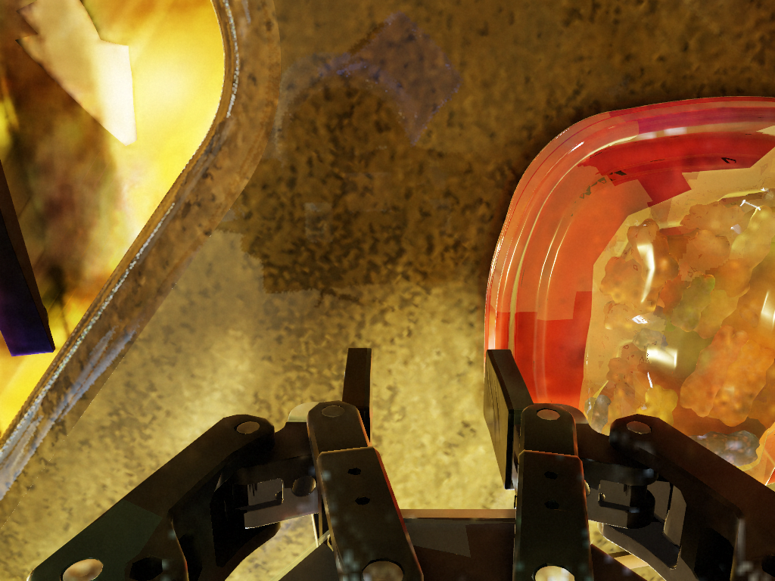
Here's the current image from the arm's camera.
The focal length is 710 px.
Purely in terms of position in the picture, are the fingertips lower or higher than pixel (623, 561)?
In the picture, the fingertips appear higher than pixel (623, 561).

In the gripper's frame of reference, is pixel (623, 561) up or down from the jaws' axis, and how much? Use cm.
Looks like 12.3 centimeters down.

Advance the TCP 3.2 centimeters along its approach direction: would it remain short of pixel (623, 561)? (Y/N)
Y

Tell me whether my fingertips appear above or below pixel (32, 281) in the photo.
The fingertips appear below pixel (32, 281) in the photo.

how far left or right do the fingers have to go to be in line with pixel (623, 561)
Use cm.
That's 9.1 centimeters right.

